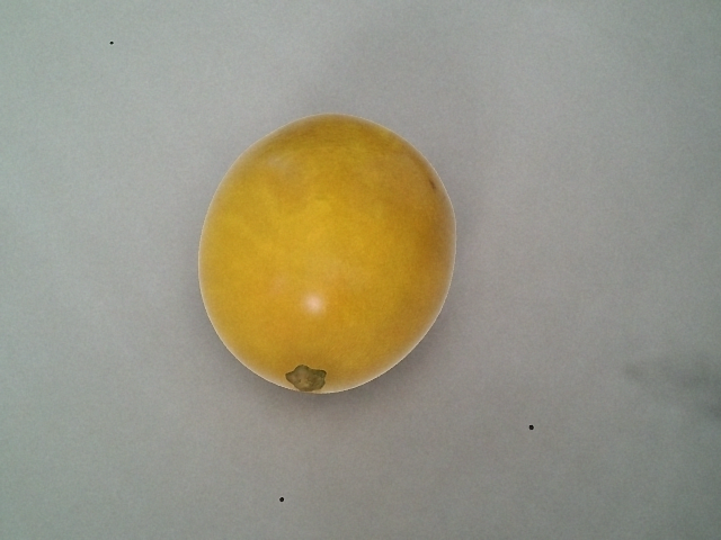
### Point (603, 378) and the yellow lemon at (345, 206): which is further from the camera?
Probably point (603, 378).

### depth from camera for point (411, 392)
Maybe 0.27 m.

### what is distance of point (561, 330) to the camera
0.29 m or so.

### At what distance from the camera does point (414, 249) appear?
0.24 m or so.

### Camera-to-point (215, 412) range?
The depth is 0.26 m.

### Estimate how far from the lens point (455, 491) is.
Estimated at 0.25 m.

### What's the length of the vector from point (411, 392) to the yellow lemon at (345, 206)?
About 0.06 m apart.

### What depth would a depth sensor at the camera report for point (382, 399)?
It's 0.27 m away.

